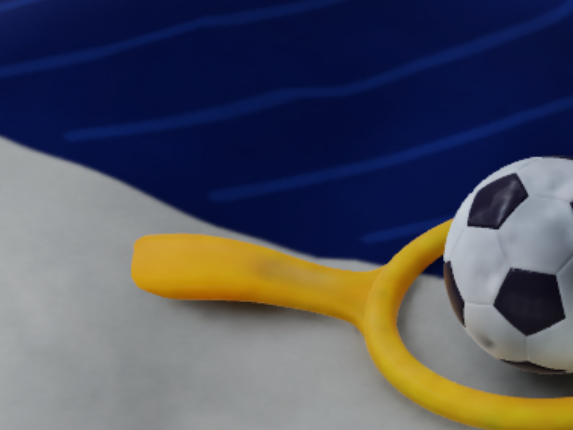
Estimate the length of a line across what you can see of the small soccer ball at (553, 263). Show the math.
Physical size ~ 3.6 cm
Endpoints: (553, 155), (553, 374)
Size in the image = 374 - 155 = 219 px
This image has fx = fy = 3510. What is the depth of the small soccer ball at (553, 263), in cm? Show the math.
Distance = focal length * physical size / size in the image = 3510 * 3.6 / 219 = 57.7 cm
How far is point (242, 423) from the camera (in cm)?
57.9
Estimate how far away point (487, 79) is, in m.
0.65
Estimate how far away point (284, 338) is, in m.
0.60
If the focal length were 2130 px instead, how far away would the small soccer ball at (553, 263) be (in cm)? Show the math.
Distance = focal length * physical size / size in the image = 2130 * 3.6 / 219 = 35.0 cm
